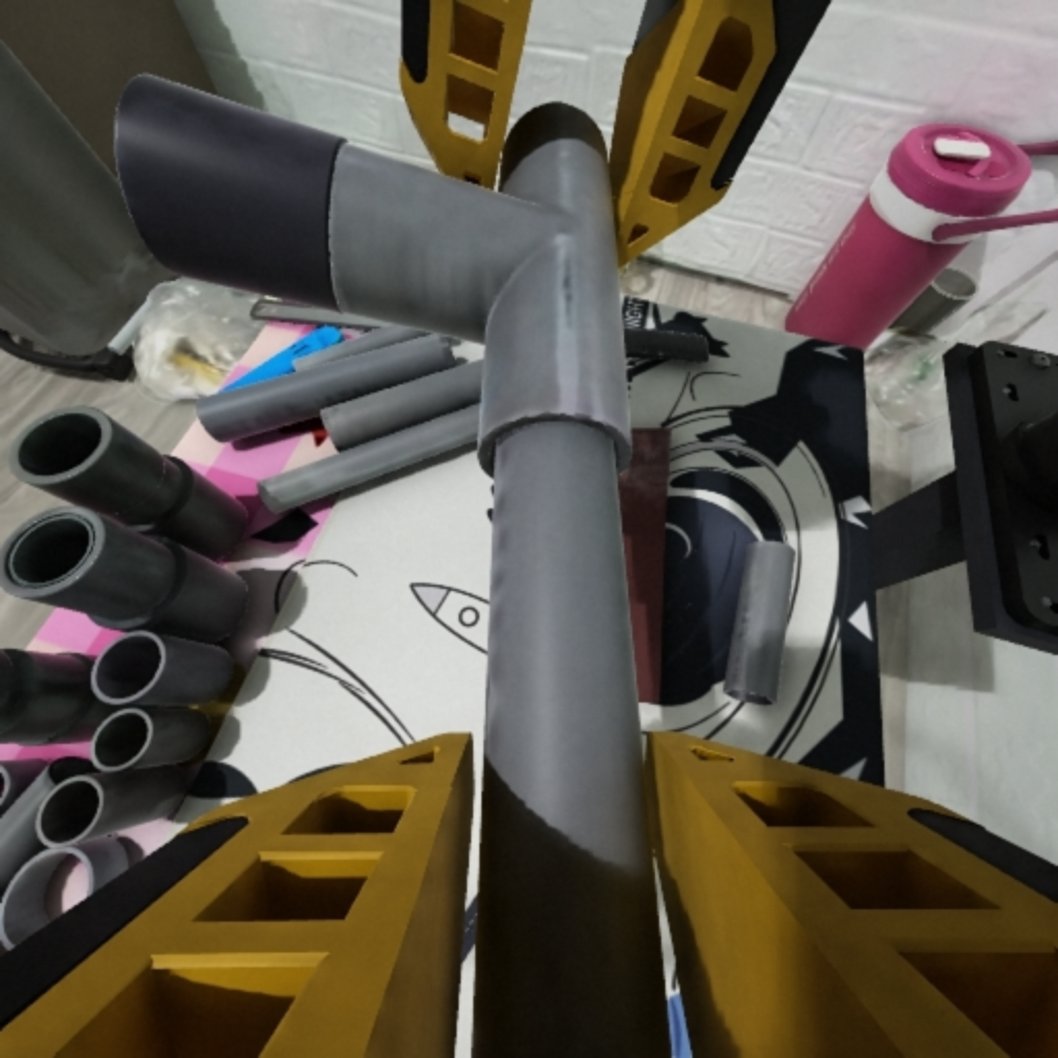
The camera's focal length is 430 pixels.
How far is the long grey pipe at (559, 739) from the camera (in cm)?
6.5
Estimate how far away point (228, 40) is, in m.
0.679
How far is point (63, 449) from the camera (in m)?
0.172
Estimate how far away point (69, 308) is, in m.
0.566
